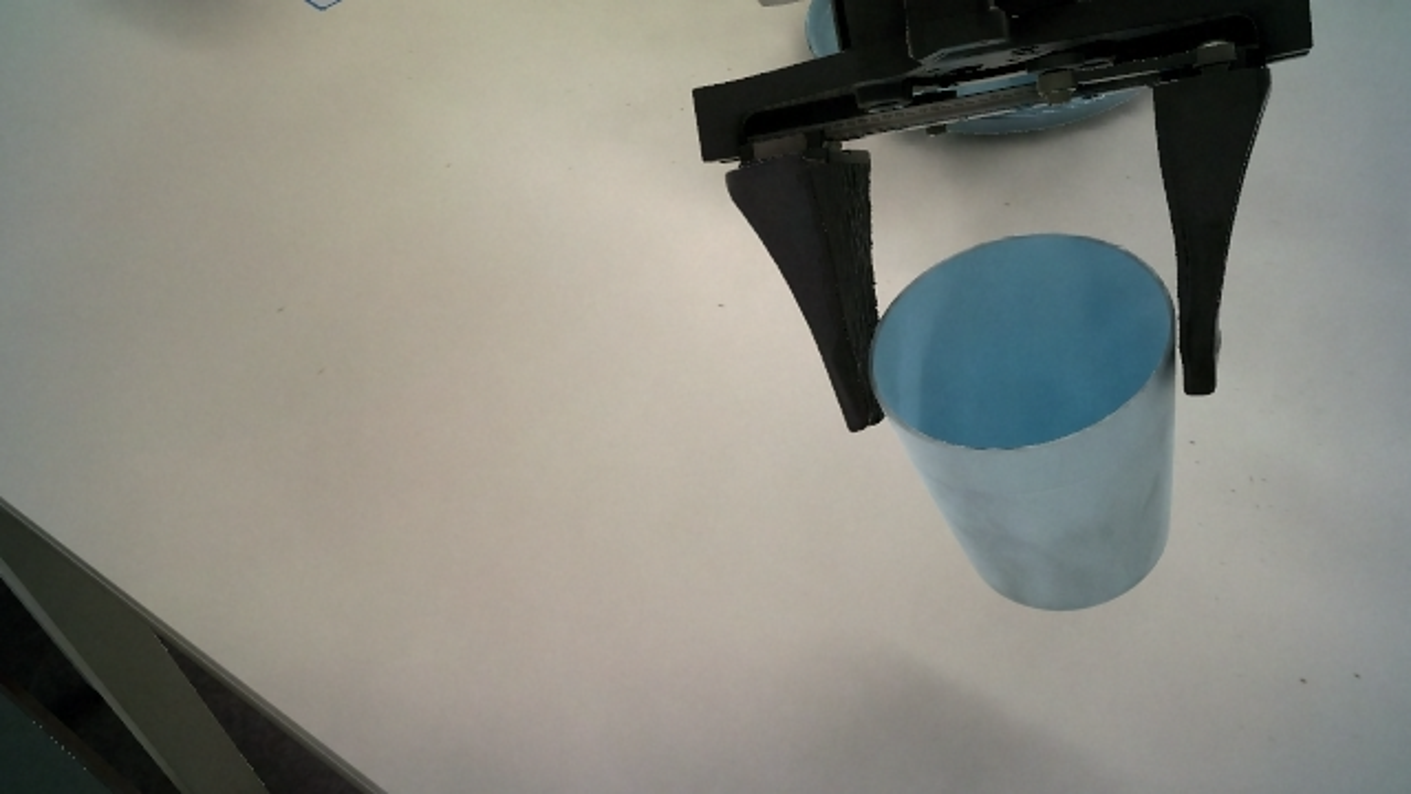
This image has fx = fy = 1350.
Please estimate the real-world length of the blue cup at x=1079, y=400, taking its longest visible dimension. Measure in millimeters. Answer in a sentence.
Lengthwise, the blue cup at x=1079, y=400 comes in at around 99mm.
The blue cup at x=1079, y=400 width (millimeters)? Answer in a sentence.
To fit around the blue cup at x=1079, y=400, the fingers should spread 69mm.
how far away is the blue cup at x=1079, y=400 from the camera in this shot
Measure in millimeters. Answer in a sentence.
The estimated depth of the blue cup at x=1079, y=400 from the camera is 384mm.
